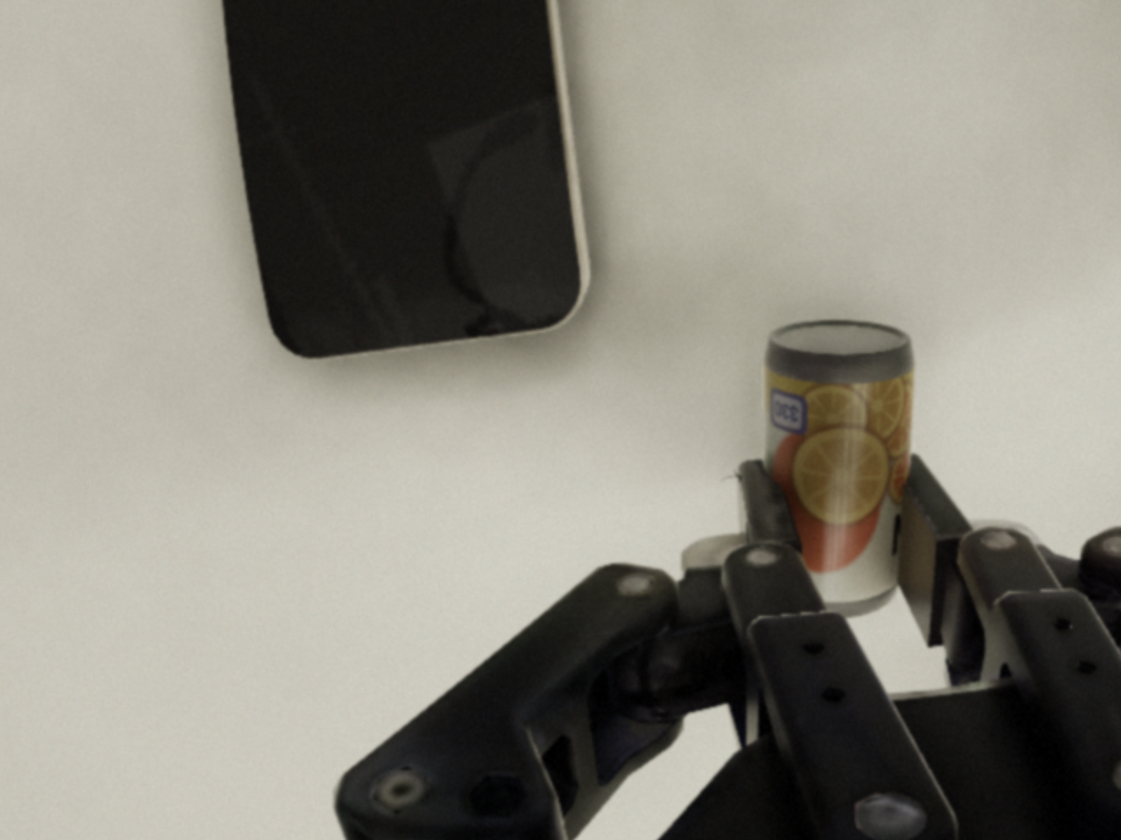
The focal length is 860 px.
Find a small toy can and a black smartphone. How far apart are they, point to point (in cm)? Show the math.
Small toy can: at (857, 448), depth ≈ 14.4 cm
Black smartphone: at (366, 175), depth ≈ 16.6 cm
Gap in the image plane ≈ 10.8 cm
Depth gap = 16.6 - 14.4 = 2.2 cm
Distance = √(gap in the image plane² + depth gap²) = √(10.8² + 2.2²) = 11.0 cm
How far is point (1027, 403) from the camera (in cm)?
20.2
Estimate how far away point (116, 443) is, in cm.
19.5
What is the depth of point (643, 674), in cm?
11.2
